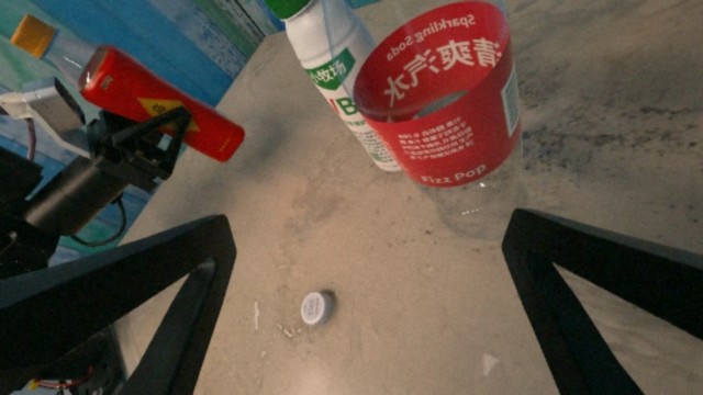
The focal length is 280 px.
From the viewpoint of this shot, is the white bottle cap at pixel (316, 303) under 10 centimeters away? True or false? False.
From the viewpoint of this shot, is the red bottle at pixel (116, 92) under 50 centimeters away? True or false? True.
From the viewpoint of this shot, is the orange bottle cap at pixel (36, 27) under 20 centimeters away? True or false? False.
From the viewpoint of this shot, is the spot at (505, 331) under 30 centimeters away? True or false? True.
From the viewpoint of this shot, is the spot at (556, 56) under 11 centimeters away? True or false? False.
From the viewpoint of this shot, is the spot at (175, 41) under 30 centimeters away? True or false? False.
